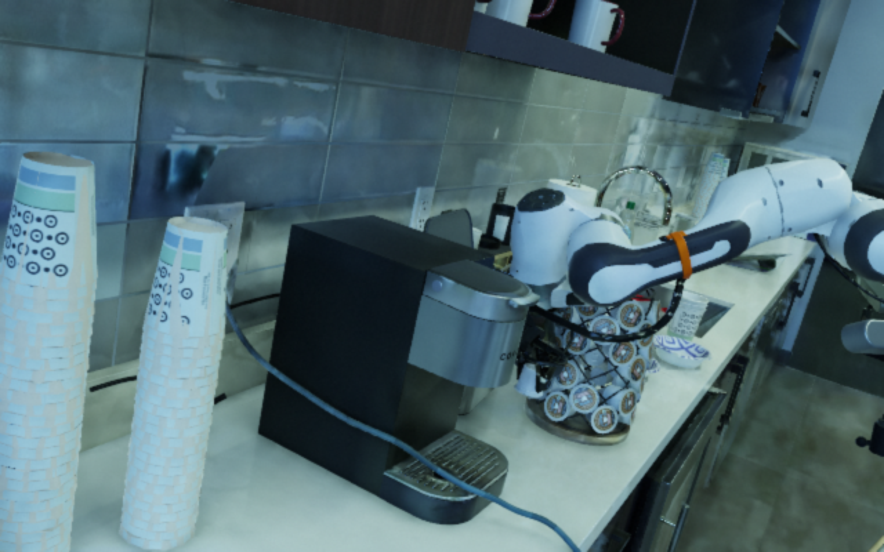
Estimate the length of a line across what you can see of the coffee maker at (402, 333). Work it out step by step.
Actual span: about 35.1 cm
Opposite edges: (280, 290), (512, 373)
Apparent span = sqrt((512 - 280)^2 + (373 - 290)^2) = 246 px
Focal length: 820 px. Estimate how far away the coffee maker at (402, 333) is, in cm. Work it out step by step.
Depth = focal length * actual span / apparent span = 820 * 35.1 / 246 = 117.0 cm
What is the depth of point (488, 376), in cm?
103.5
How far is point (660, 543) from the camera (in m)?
1.736
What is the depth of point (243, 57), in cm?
114.3
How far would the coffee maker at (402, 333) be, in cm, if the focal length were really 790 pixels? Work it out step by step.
Depth = focal length * actual span / apparent span = 790 * 35.1 / 246 = 112.7 cm
